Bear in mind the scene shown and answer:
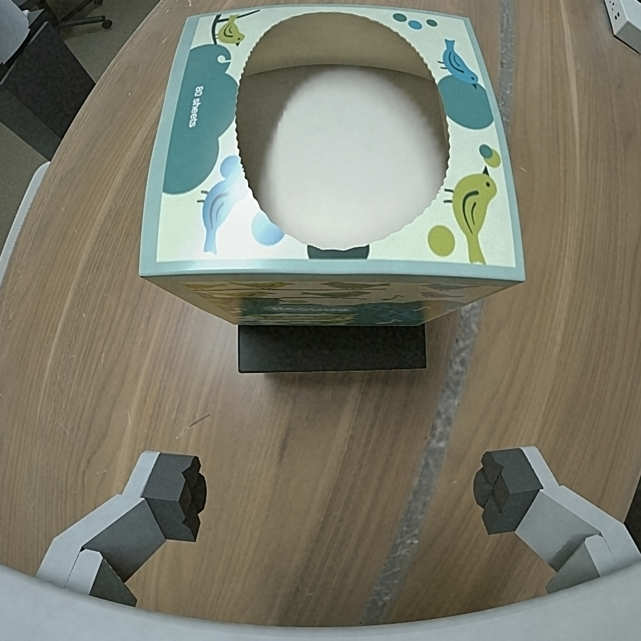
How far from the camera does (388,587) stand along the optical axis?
0.905 feet

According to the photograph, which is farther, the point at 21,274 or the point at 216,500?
the point at 21,274

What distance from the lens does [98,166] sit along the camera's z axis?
32.7 centimetres

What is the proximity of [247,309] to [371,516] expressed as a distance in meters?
0.222

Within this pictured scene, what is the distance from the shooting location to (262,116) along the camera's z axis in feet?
0.451

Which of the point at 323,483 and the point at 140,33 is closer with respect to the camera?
the point at 323,483

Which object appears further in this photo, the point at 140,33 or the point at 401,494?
the point at 140,33

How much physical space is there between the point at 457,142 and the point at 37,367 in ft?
1.283

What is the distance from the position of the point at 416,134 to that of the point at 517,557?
14.30 inches

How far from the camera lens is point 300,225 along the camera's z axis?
130 millimetres

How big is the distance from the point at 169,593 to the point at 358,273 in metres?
0.357

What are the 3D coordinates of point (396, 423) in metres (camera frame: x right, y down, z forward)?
(0.062, 0.084, 0.295)

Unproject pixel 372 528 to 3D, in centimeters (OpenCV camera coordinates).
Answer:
(4.4, 17.5, 28.4)

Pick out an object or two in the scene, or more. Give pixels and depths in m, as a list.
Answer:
- black lid (324, 346): 0.222 m
- teal bird tissue box (306, 177): 0.132 m
- white power outlet box (617, 33): 0.355 m

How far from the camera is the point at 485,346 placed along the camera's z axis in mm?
303

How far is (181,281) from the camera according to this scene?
106 millimetres

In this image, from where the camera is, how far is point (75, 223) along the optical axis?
0.319 meters

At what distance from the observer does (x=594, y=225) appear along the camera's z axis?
0.319 m
